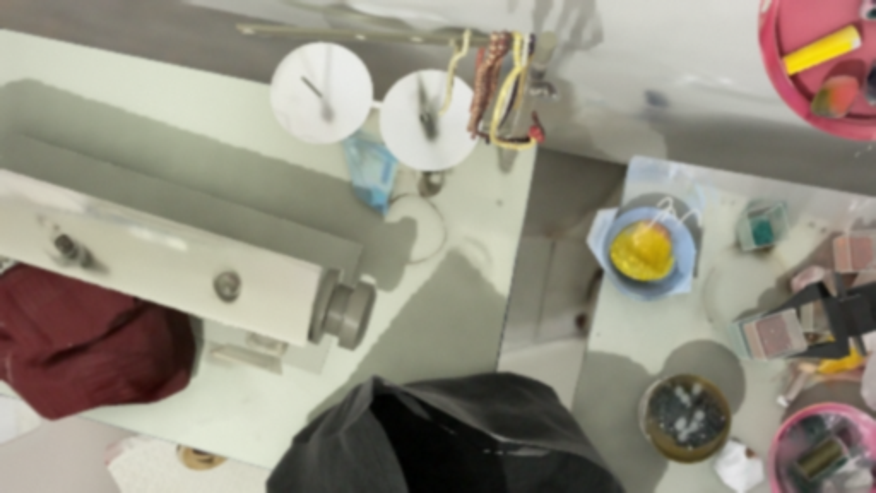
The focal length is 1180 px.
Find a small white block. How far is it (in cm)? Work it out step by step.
Pixel: (748, 464)
Endpoints: (720, 453), (760, 482)
Size in the image = sqrt((760 - 720)^2 + (482 - 453)^2) = 49 px
Physical size: about 6.5 cm
Depth = focal length * physical size / size in the image = 1180 * 6.5 / 49 = 156.5 cm
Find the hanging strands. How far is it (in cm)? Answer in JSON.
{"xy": [485, 93], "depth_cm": 108.4}
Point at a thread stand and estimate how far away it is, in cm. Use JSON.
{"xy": [303, 96], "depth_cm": 145.3}
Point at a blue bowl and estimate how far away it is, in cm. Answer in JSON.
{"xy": [683, 283], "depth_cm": 147.9}
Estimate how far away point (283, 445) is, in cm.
149.2
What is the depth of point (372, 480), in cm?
122.3
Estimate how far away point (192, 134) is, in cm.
153.1
